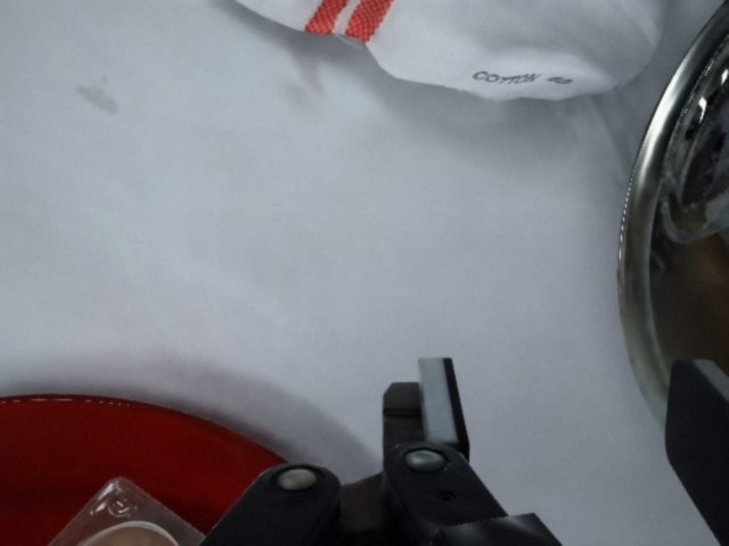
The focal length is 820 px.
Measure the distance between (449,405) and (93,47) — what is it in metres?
0.19

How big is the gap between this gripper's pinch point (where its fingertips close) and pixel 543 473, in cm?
18.7

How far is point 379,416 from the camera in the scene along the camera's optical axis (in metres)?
0.32

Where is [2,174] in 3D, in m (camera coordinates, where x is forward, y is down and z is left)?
(0.277, -0.033, 0.121)

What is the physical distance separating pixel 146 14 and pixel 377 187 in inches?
3.85

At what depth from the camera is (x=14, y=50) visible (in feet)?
0.88

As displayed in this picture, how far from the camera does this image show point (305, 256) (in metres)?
0.30

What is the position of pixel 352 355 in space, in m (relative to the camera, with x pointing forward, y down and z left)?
(0.314, 0.031, 0.005)

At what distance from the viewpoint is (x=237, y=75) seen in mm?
281

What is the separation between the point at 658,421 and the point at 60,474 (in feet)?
0.67

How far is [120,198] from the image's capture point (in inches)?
11.22

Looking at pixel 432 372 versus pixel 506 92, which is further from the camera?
pixel 506 92

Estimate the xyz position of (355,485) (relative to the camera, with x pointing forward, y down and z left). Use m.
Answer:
(0.122, 0.032, 0.001)

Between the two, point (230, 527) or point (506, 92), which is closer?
point (230, 527)

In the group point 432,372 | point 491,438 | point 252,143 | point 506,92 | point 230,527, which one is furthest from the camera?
point 491,438

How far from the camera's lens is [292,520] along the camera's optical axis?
0.342 ft

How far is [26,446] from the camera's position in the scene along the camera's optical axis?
27.8 centimetres

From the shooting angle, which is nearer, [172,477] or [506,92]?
[506,92]

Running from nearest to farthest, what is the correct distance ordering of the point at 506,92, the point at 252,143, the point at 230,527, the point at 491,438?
1. the point at 230,527
2. the point at 506,92
3. the point at 252,143
4. the point at 491,438

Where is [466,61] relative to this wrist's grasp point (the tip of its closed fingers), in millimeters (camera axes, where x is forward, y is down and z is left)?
(56, -83, 10)

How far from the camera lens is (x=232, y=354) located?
0.31 m

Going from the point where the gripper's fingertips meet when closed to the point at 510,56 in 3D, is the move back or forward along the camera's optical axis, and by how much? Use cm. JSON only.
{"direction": "forward", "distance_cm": 5.3}

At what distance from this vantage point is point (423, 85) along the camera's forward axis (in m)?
0.29

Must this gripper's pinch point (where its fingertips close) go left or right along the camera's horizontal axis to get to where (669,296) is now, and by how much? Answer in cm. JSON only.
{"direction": "right", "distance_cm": 8.1}

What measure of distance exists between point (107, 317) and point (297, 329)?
0.07 meters

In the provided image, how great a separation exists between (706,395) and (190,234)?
0.20 metres

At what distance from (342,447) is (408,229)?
9.0 cm
